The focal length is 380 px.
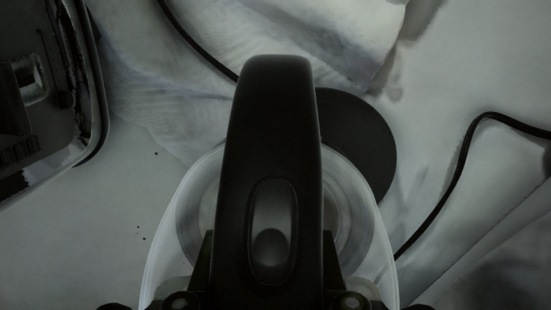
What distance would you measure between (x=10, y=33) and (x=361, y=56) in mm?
227

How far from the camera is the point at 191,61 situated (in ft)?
1.00

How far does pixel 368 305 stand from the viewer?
118mm

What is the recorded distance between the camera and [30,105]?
0.781ft

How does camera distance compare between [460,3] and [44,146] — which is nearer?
[44,146]

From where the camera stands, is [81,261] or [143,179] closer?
[143,179]

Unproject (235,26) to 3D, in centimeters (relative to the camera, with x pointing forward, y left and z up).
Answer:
(30.3, 3.1, 10.1)

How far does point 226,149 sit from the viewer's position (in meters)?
0.14

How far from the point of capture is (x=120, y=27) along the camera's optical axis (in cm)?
28.3

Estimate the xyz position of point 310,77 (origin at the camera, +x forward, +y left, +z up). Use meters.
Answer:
(0.165, -0.015, 0.033)

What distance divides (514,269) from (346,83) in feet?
0.63

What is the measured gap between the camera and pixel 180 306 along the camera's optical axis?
117 mm

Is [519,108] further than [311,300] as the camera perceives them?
Yes

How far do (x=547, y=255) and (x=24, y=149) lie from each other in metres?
0.36

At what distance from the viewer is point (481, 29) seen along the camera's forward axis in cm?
30.6

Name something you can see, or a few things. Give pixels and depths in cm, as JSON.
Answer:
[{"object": "black power cord", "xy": [457, 175], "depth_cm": 31.4}]

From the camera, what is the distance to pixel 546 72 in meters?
0.32

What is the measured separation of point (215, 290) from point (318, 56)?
23.2cm
